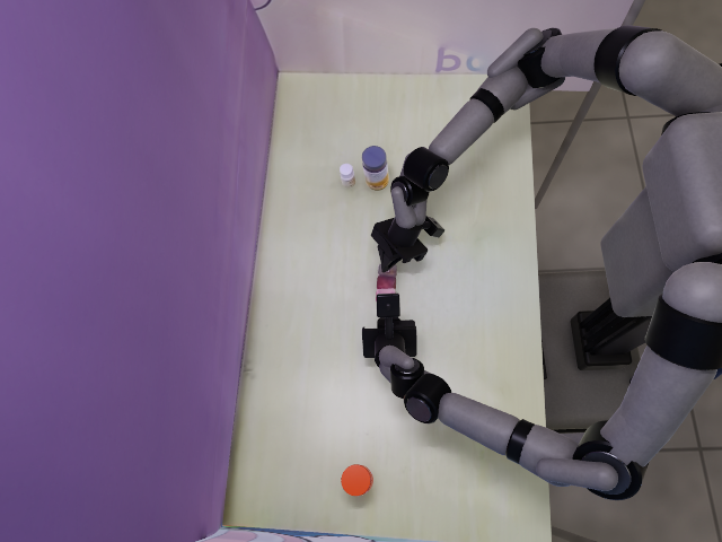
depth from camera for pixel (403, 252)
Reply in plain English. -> The scene depth at pixel (403, 252) is 3.6 feet.
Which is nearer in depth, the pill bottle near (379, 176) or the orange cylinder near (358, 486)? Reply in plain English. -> Looking at the pill bottle near (379, 176) and the orange cylinder near (358, 486), what sits nearer the lens is the orange cylinder.
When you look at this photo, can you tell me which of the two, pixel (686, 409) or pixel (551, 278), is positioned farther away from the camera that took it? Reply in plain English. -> Comparing how far pixel (686, 409) and pixel (551, 278) are from the camera, the farther is pixel (551, 278).
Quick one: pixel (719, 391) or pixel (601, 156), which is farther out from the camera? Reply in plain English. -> Out of pixel (601, 156) and pixel (719, 391), the one further from the camera is pixel (601, 156).
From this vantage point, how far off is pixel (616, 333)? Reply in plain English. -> In this image, the depth of pixel (616, 333) is roughly 4.5 feet.
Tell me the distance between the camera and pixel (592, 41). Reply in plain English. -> The camera's distance to pixel (592, 41) comes out to 2.8 feet.
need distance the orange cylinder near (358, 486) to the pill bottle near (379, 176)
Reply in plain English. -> Straight-line distance, the orange cylinder near (358, 486) to the pill bottle near (379, 176): 2.1 feet.
